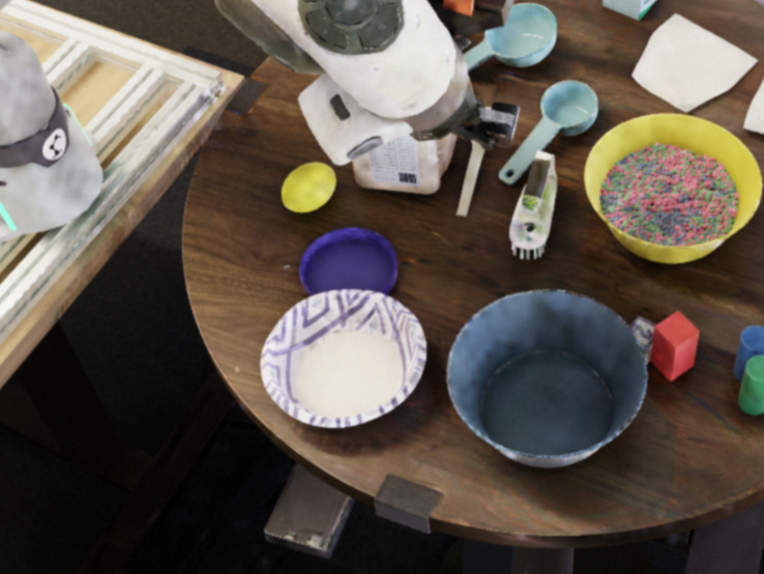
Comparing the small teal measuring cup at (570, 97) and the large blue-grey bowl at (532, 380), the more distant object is the small teal measuring cup.
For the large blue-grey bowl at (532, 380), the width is 17 centimeters.
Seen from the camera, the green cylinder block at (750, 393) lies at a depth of 114 centimeters.
